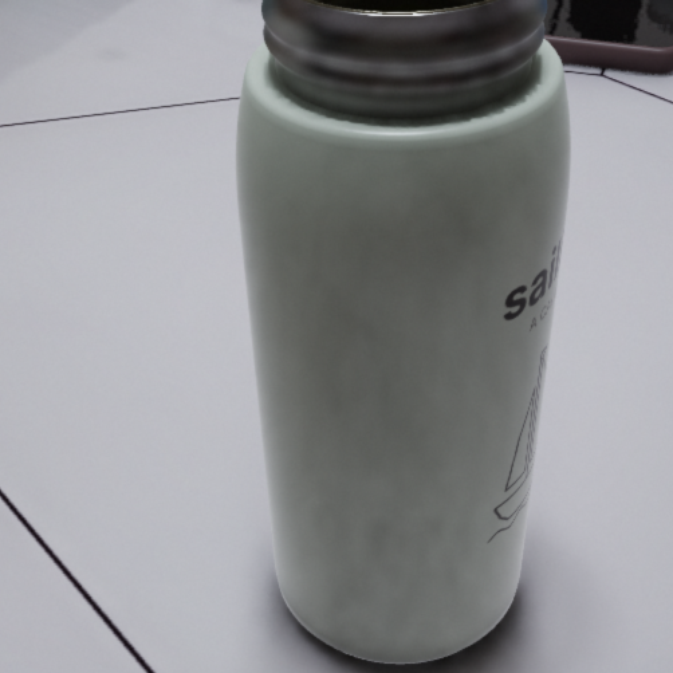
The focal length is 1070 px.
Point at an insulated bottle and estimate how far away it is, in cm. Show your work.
Location: (397, 539)
Endpoints: (250, 331), (550, 331)
Size in pixels = 550 - 250 = 300 px
True size: about 6.1 cm
Depth = focal length * true size / size in pixels = 1070 * 6.1 / 300 = 21.8 cm
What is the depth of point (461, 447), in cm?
21.8
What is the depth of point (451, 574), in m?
0.24
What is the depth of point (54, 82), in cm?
53.8
